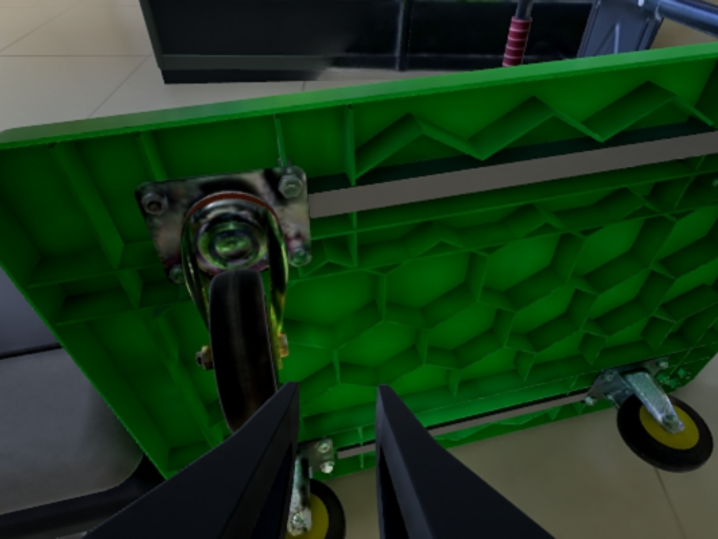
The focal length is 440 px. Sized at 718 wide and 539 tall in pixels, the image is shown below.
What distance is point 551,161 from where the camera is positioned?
0.299m

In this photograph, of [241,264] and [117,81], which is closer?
[241,264]

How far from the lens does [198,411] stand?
40.7 centimetres

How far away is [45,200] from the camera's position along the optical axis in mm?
258

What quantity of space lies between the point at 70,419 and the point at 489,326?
423 mm

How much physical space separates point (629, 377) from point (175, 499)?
1.996 feet

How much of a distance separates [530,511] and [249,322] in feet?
1.621

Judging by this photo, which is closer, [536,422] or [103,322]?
[103,322]

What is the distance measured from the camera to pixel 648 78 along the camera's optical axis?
30.9 centimetres

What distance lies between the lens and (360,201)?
283mm

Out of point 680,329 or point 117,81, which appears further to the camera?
point 117,81

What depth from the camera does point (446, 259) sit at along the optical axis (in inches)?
14.97

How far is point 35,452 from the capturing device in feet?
1.266

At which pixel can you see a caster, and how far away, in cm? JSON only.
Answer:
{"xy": [221, 210], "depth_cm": 24.3}

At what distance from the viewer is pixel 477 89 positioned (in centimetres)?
28.2

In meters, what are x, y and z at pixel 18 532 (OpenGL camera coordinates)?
(-0.341, -0.263, -0.426)

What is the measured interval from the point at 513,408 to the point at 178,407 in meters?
0.393

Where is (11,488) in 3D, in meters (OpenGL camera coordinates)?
(-0.311, -0.196, -0.381)
